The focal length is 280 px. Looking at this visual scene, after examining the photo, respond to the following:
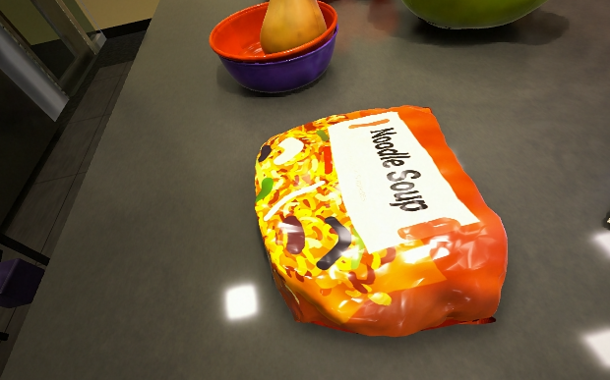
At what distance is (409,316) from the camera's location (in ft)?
0.445

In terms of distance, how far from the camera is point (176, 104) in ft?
1.075

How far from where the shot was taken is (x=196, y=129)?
0.292 m

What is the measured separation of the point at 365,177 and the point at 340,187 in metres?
0.016

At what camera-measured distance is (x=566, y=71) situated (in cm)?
26.6

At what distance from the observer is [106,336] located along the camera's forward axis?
0.567ft

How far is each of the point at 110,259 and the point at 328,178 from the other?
17.1cm

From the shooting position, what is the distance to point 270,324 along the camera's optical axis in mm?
163

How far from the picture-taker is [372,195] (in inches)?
6.40

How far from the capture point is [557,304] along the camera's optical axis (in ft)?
0.488

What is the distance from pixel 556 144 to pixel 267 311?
0.804 ft

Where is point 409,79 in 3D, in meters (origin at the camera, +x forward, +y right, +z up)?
(0.294, 0.110, 0.116)

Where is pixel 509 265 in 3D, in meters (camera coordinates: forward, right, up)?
(0.165, 0.120, -0.045)

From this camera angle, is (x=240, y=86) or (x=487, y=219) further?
(x=240, y=86)

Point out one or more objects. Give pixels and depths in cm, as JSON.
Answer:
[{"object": "purple bowl", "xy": [264, 77], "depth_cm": 28.0}, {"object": "orange noodle packet", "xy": [421, 234], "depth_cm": 14.5}, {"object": "red bowl", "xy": [236, 29], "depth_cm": 34.3}]

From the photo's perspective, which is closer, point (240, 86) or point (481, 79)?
point (481, 79)

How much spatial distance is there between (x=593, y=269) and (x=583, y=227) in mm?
28

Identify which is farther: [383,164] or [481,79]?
[481,79]
